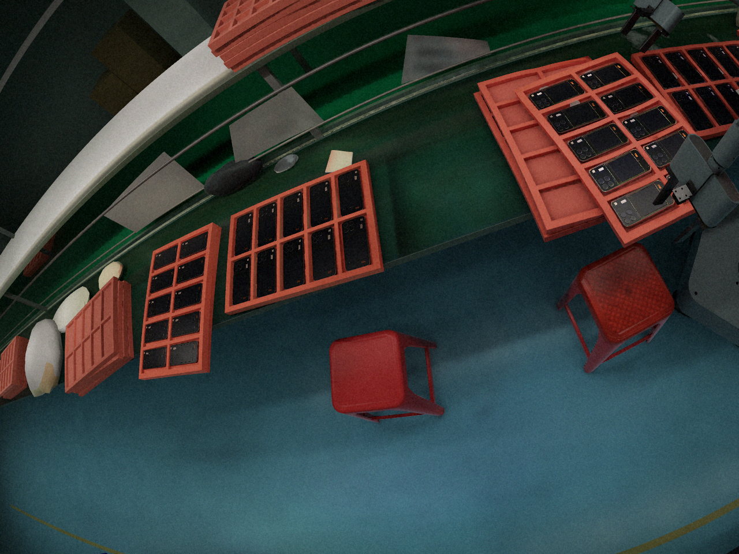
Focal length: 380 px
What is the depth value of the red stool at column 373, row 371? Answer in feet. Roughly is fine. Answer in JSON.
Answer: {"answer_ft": 4}
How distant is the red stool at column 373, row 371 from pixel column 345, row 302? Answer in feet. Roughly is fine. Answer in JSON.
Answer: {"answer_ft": 2}
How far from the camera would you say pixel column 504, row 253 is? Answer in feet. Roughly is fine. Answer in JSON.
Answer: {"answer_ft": 6}
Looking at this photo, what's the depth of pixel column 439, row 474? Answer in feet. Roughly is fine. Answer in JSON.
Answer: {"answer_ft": 5}
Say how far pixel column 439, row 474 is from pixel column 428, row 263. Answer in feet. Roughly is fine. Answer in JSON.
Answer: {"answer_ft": 3}
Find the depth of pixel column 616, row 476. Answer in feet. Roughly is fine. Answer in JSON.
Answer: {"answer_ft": 4}
